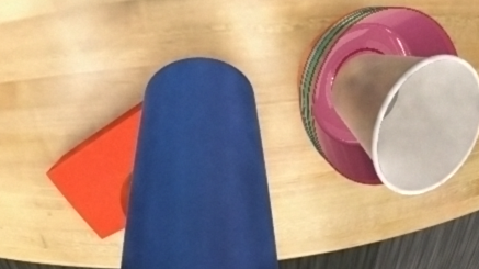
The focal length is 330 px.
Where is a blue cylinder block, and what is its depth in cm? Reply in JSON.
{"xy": [197, 216], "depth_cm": 6.6}
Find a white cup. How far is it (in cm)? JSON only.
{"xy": [409, 127], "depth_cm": 20.1}
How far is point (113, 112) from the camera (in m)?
0.263
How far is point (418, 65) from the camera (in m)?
0.135
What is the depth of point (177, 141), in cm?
8.1
